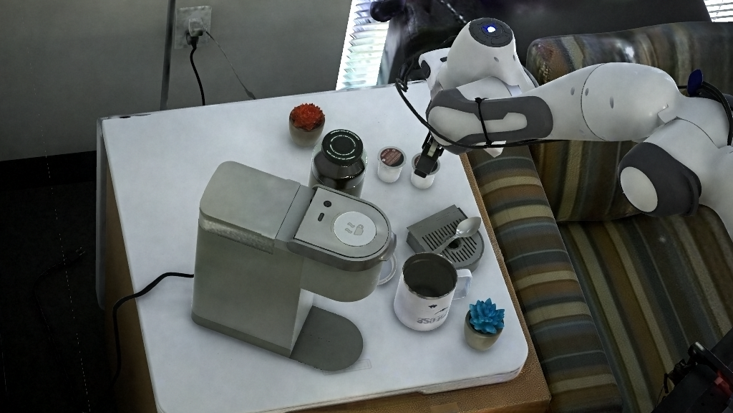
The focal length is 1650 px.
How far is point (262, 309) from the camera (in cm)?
249.2
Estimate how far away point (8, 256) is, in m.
3.434
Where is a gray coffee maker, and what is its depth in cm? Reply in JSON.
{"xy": [268, 234], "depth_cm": 234.9}
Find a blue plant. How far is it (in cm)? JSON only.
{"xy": [481, 318], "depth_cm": 257.1}
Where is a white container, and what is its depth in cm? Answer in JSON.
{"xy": [424, 305], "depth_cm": 257.5}
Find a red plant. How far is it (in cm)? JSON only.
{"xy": [303, 128], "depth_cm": 279.1}
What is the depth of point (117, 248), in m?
2.870
